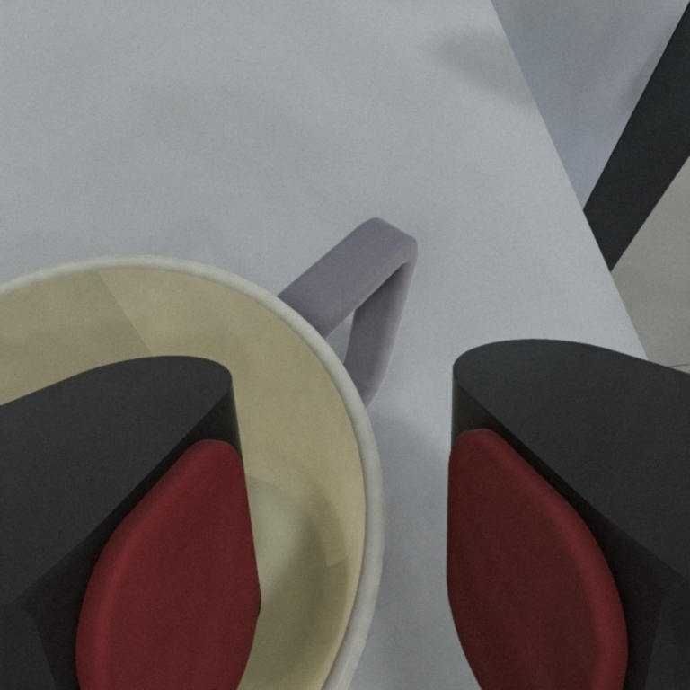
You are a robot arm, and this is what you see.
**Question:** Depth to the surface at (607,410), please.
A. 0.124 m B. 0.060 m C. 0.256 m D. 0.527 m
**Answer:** B

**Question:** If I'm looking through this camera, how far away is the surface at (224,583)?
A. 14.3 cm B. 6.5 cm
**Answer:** B

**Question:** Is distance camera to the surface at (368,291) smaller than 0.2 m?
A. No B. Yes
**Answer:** B

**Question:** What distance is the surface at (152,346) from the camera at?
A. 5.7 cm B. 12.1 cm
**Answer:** B

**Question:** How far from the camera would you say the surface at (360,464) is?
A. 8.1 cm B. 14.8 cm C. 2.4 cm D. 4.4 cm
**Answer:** A

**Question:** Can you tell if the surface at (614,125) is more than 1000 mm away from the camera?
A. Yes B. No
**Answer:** B

